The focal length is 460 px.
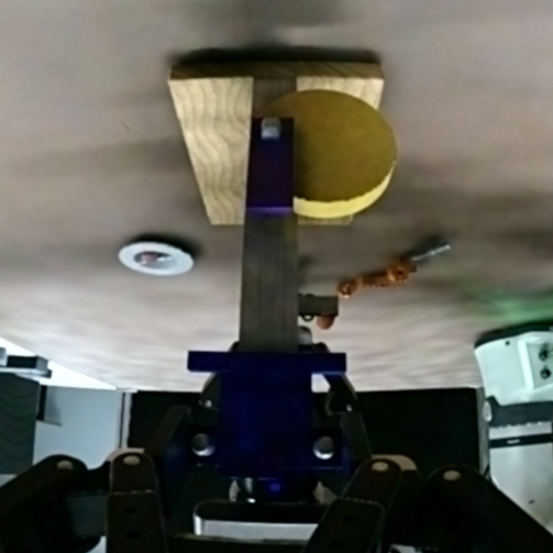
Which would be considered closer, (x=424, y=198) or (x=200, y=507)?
(x=200, y=507)

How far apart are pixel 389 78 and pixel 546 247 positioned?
29.5 centimetres

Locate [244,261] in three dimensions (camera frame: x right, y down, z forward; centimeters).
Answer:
(-1.2, -0.6, 18.1)

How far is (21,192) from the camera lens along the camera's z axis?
1.131 ft

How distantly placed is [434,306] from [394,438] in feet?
2.68

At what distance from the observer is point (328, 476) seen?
127.2cm

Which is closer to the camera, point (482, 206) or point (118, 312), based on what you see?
point (482, 206)

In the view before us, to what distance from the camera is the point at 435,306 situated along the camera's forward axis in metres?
0.60

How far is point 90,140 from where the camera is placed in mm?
288

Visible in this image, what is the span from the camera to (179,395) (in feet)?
4.65

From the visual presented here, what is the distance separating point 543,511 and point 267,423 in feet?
2.06

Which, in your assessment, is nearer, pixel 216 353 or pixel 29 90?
pixel 216 353

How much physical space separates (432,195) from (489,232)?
94mm

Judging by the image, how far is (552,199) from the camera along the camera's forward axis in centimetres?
33.4

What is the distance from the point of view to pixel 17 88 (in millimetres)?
235

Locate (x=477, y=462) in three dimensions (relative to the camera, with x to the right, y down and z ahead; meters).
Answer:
(0.610, 0.559, 1.238)

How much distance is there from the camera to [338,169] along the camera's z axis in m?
0.18
